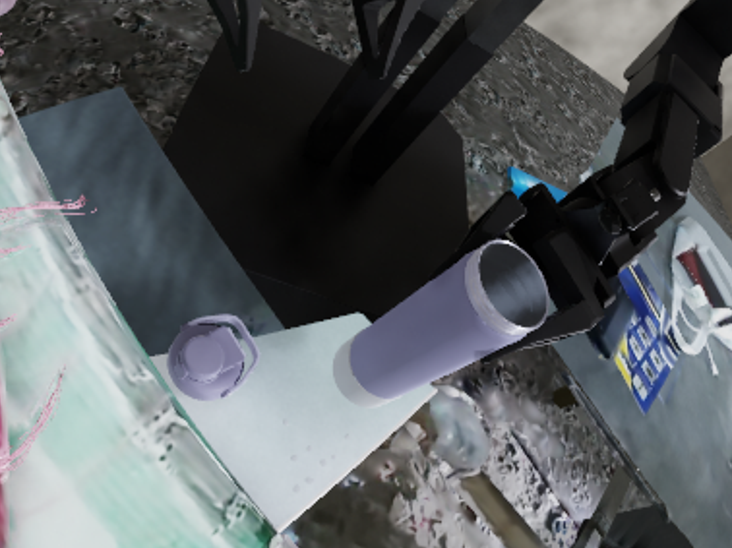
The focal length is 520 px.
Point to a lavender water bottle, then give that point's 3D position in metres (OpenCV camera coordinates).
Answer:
(409,345), at (0.031, 0.051, 0.370)

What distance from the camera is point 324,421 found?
0.50 m

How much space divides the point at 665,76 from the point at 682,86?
2.2 centimetres

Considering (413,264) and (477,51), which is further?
(413,264)

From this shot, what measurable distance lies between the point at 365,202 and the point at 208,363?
1.851 ft

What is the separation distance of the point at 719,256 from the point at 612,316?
0.55 m

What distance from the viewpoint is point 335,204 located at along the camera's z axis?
2.924 feet

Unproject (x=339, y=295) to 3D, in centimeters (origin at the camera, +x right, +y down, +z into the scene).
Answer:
(-4.1, 3.3, 80.7)

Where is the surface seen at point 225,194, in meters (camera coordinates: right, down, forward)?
(-0.219, -0.124, 0.783)

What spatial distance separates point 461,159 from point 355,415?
0.79m

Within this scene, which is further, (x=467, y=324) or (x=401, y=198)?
(x=401, y=198)

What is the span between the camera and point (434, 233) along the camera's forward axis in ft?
3.24

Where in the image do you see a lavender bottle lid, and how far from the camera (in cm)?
(202, 370), 41.5 cm

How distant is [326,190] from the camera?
0.90 m

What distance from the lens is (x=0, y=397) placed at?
0.10m

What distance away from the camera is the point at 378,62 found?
33.9 centimetres

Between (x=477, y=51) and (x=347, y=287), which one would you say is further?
(x=347, y=287)

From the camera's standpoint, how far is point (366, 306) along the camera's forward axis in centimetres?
82.4

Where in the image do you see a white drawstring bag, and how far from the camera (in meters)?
(709, 277), 0.812 meters

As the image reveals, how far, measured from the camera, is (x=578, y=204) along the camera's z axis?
1.236ft
